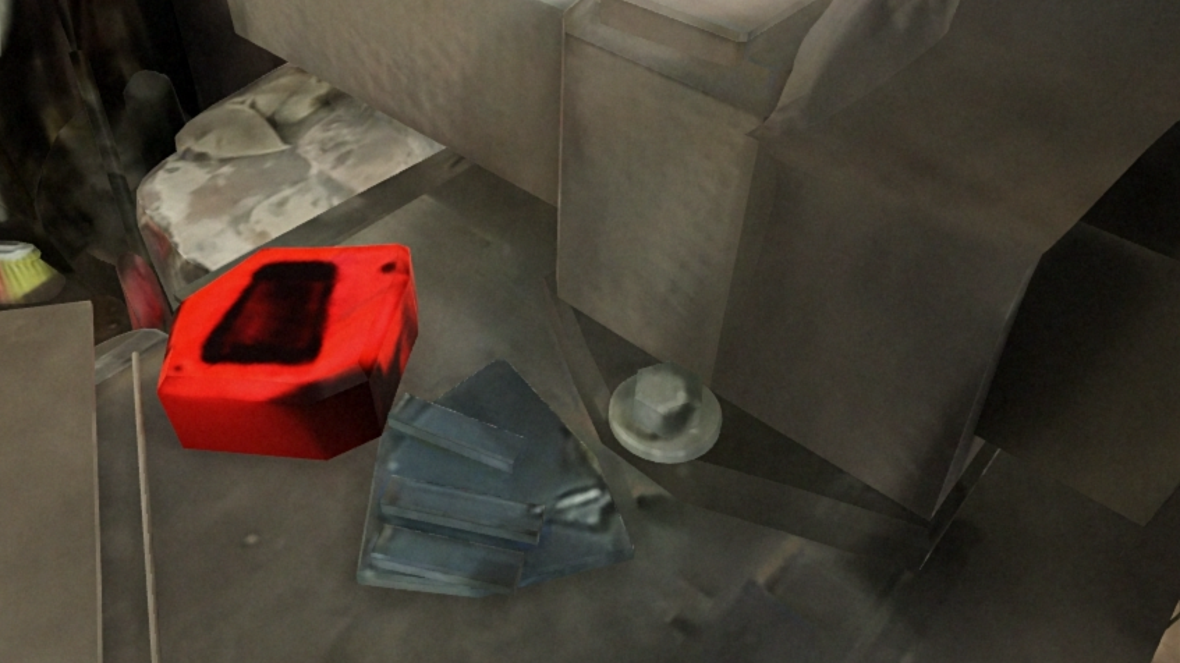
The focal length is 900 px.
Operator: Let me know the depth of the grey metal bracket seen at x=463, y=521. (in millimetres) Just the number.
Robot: 235
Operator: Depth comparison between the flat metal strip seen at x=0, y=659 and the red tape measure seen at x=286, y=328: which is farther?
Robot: red tape measure
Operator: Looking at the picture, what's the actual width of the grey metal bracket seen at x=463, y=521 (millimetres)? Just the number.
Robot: 65
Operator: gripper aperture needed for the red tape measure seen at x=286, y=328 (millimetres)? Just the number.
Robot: 69
